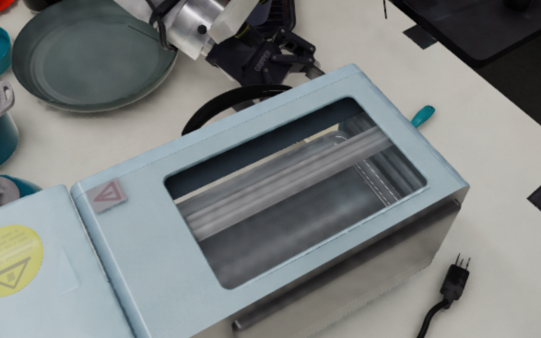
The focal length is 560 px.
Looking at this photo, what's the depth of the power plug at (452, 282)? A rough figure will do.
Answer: 64 centimeters
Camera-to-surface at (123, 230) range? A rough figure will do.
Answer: 48 centimeters
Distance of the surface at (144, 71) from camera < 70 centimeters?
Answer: no
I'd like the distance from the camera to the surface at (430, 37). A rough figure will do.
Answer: 91 centimeters
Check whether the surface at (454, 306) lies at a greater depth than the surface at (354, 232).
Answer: yes
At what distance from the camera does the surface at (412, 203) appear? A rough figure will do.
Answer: 49 centimeters
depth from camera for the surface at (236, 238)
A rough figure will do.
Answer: 58 centimeters
